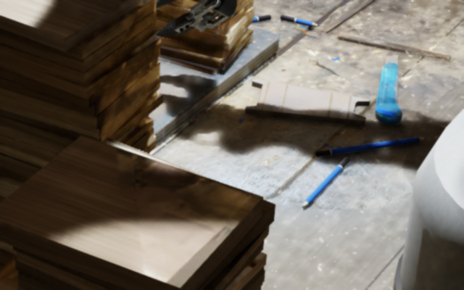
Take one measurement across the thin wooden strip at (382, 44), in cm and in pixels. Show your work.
Physical span ≈ 17.4 cm
Endpoints: (337, 35), (450, 58)
Span in the image = √((450 - 337)² + (58 - 35)²) = 115 px
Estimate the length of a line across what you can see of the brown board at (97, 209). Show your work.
Physical span ≈ 17.3 cm
Endpoints: (22, 184), (227, 253)
Span in the image = √((227 - 22)² + (253 - 184)²) = 216 px
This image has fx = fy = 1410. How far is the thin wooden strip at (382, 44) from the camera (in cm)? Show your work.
Distance from the camera = focal length × physical span / span in the image = 1410 × 17.4 / 115 = 213.3 cm
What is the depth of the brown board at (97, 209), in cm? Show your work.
Distance from the camera = focal length × physical span / span in the image = 1410 × 17.3 / 216 = 112.9 cm
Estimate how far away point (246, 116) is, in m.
1.949
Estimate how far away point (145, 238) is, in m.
1.049
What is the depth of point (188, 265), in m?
1.024
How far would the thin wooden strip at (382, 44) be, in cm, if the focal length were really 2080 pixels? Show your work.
Distance from the camera = focal length × physical span / span in the image = 2080 × 17.4 / 115 = 314.7 cm
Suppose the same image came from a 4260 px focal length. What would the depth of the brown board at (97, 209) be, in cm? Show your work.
Distance from the camera = focal length × physical span / span in the image = 4260 × 17.3 / 216 = 341.2 cm
